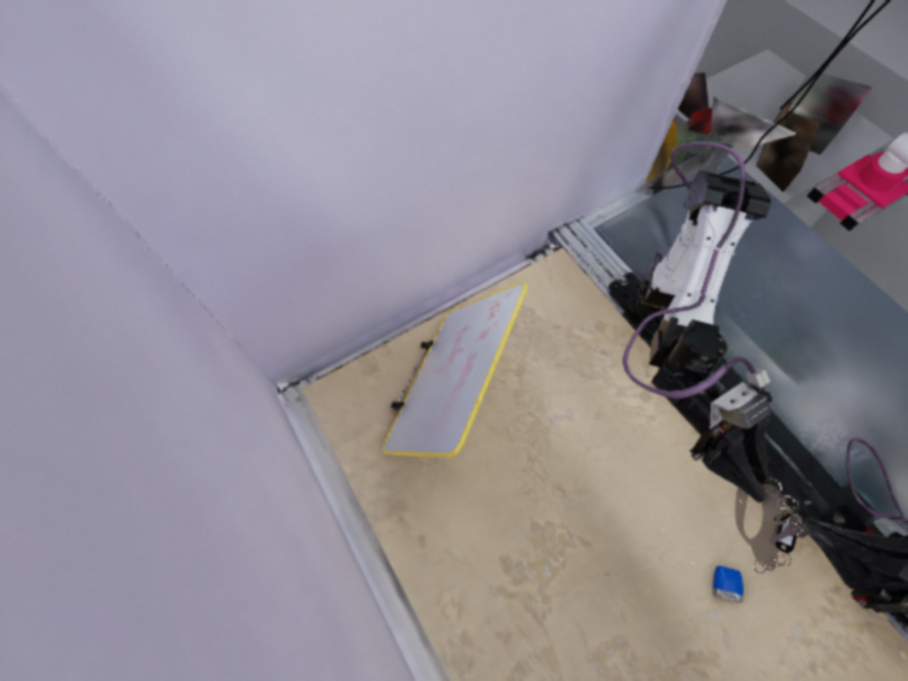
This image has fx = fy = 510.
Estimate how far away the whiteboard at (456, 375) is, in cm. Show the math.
Physical size: about 34.9 cm
Opposite edges: (418, 455), (497, 291)
Size in pixels = sqrt((497 - 418)^2 + (455 - 291)^2) = 182 px
Distance from the camera = focal length * physical size / size in pixels = 510 * 34.9 / 182 = 97.8 cm
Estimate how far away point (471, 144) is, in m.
0.86
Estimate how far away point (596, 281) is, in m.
1.20
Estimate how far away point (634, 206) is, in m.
1.29
